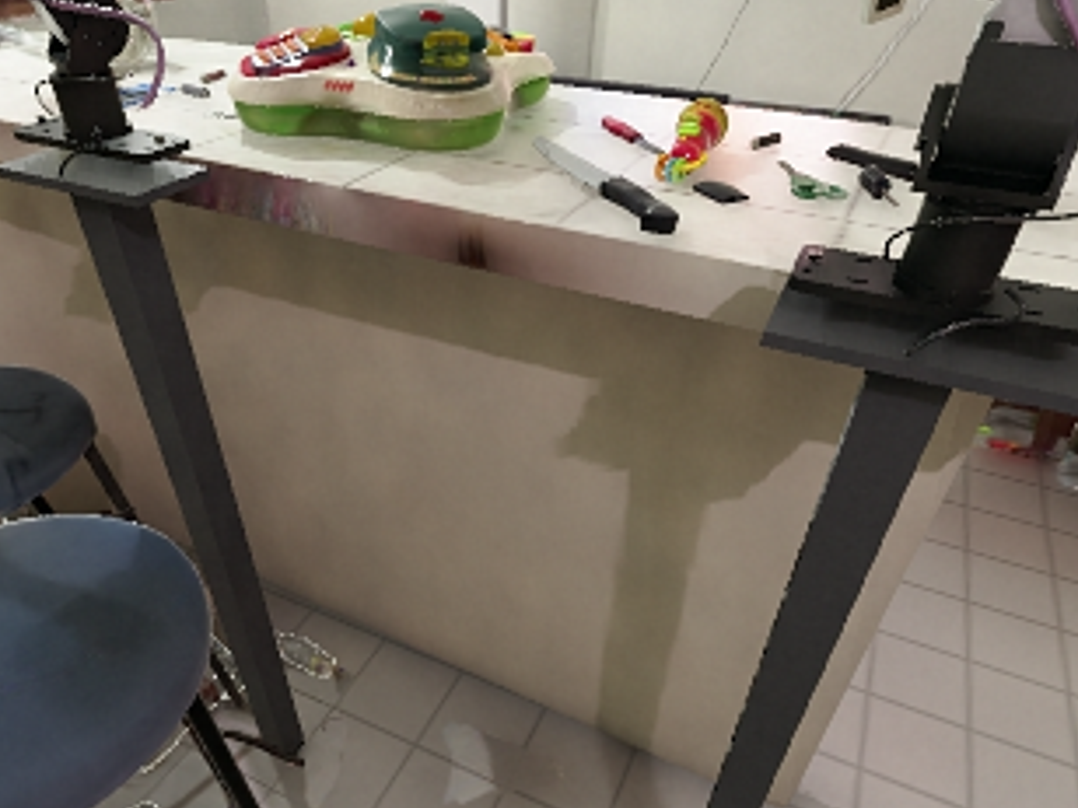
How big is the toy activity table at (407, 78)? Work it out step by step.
Actual span ~ 43.2 cm
Edges: (231, 78), (548, 78)
Apparent span = 548 - 231 = 317 px
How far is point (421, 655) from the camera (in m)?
1.753
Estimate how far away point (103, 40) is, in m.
0.744
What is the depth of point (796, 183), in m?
0.830
